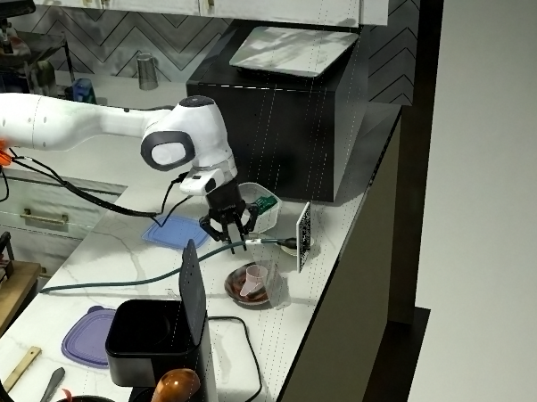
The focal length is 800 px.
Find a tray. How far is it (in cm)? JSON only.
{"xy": [260, 61], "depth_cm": 195.9}
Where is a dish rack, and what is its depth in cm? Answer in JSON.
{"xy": [43, 82], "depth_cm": 240.3}
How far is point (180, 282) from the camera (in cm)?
123.8
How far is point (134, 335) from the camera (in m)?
1.375
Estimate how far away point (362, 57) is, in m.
2.224
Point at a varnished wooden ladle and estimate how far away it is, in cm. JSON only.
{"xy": [169, 393], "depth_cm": 129.5}
